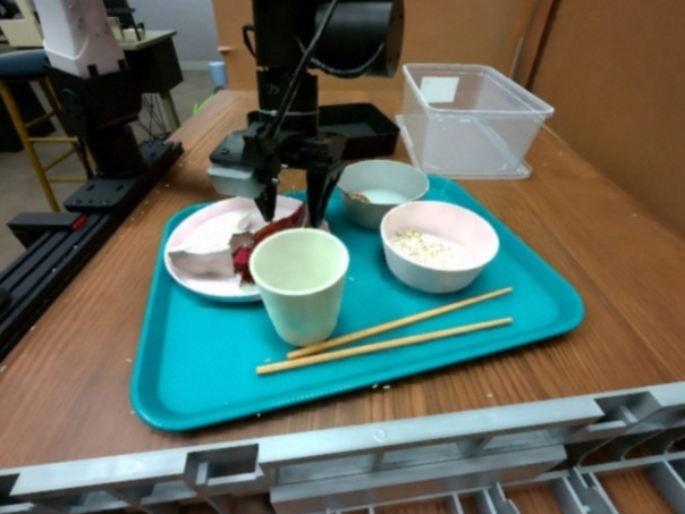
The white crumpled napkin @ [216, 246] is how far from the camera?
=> approximately 12.6 in
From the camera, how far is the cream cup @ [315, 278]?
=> approximately 12.0 in
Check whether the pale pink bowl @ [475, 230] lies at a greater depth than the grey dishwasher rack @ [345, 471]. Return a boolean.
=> true
